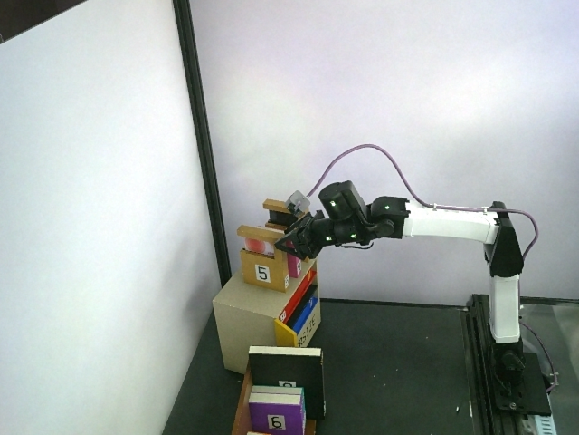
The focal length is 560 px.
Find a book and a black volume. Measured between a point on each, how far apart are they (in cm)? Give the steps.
Book: at (262, 387), depth ≈ 122.1 cm
Black volume: at (263, 363), depth ≈ 118.8 cm
Offset in the image plane ≈ 6.0 cm
Depth offset = 122.1 − 118.8 = 3.3 cm
Total distance = √(offset in the image plane² + depth offset²) = √(6.0² + 3.3²) = 6.8 cm
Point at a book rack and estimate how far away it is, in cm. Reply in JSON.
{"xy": [244, 420], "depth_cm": 115.1}
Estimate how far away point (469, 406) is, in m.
1.291
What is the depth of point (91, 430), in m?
0.989
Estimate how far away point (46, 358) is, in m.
0.848
